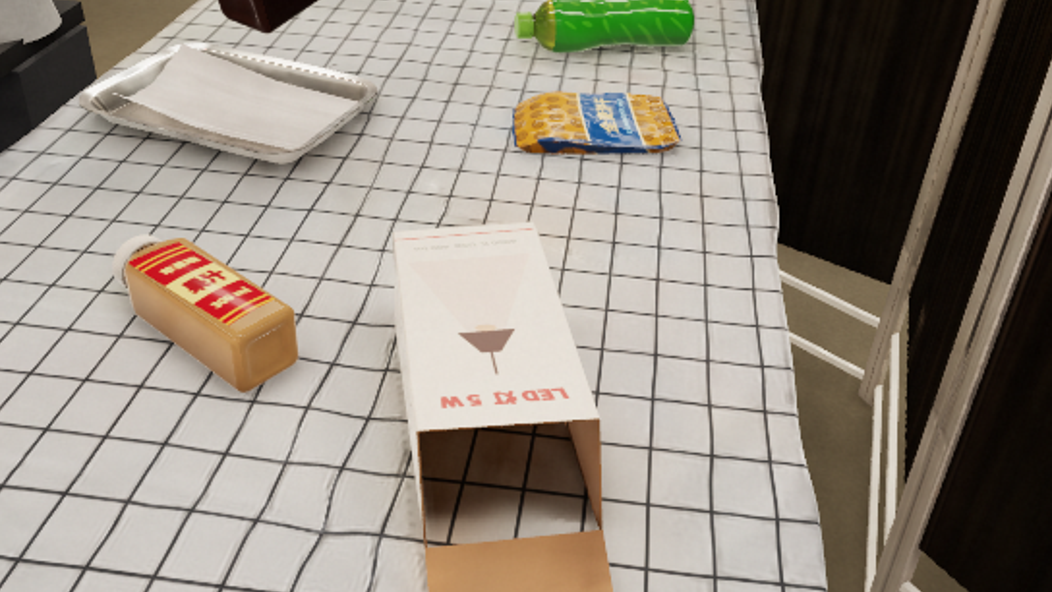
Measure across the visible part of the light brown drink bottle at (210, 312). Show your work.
Actual size ≈ 6.5 cm
Endpoints: (183, 350), (239, 274)
Size in pixels = √((239 - 183)² + (350 - 274)²) = 94 px
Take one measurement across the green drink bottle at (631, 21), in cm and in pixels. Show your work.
Actual size ≈ 19.3 cm
Endpoints: (533, 24), (693, 20)
Size in pixels = √((693 - 533)² + (24 - 20)²) = 160 px
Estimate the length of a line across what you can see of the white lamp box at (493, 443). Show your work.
Actual size ≈ 10.6 cm
Endpoints: (411, 453), (601, 431)
Size in pixels = √((601 - 411)² + (453 - 431)²) = 191 px
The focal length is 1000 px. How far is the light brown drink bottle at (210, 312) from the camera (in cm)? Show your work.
Depth = focal length × actual size / size in pixels = 1000 × 6.5 / 94 = 69.1 cm
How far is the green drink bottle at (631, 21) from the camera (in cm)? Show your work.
Depth = focal length × actual size / size in pixels = 1000 × 19.3 / 160 = 120.6 cm
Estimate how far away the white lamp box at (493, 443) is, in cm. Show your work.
Depth = focal length × actual size / size in pixels = 1000 × 10.6 / 191 = 55.5 cm
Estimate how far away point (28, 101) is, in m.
1.09
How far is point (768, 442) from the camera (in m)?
0.65
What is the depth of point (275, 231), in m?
0.83
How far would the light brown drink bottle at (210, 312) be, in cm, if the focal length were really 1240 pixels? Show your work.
Depth = focal length × actual size / size in pixels = 1240 × 6.5 / 94 = 85.7 cm
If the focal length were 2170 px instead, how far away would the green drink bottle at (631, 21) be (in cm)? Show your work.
Depth = focal length × actual size / size in pixels = 2170 × 19.3 / 160 = 261.8 cm
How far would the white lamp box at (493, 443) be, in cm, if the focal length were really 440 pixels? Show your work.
Depth = focal length × actual size / size in pixels = 440 × 10.6 / 191 = 24.4 cm
